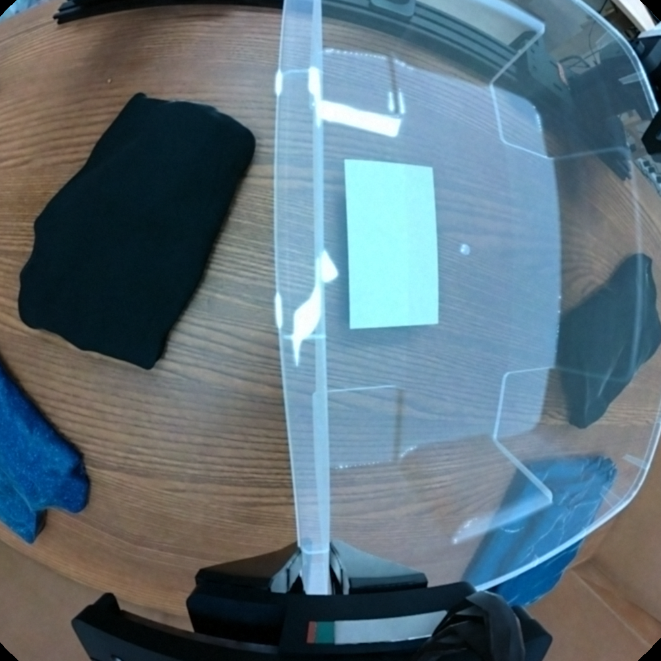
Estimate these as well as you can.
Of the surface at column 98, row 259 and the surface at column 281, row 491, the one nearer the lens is the surface at column 98, row 259.
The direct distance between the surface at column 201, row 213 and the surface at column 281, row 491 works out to 24 cm.
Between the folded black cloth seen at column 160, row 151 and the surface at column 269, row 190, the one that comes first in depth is the folded black cloth seen at column 160, row 151.
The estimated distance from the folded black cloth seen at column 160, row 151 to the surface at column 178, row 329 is 13 cm.
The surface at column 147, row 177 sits 17 cm from the camera.
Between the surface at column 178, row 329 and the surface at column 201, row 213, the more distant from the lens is the surface at column 178, row 329.
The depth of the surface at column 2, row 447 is 17 cm.
